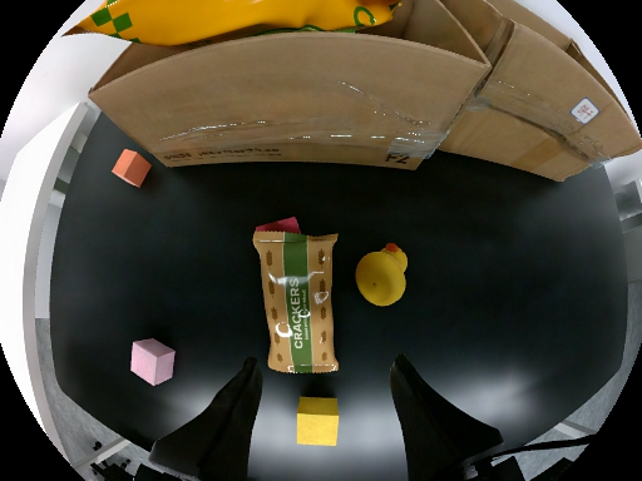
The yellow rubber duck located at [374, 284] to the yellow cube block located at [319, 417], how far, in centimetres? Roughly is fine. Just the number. 12
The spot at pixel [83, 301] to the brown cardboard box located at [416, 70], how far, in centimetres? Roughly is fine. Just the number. 46
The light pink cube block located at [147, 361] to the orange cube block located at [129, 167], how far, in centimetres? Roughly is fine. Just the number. 22
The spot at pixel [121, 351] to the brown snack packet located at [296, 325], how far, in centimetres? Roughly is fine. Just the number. 24
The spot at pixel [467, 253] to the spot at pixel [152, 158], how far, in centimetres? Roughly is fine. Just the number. 41
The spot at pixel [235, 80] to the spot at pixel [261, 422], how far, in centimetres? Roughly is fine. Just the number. 29
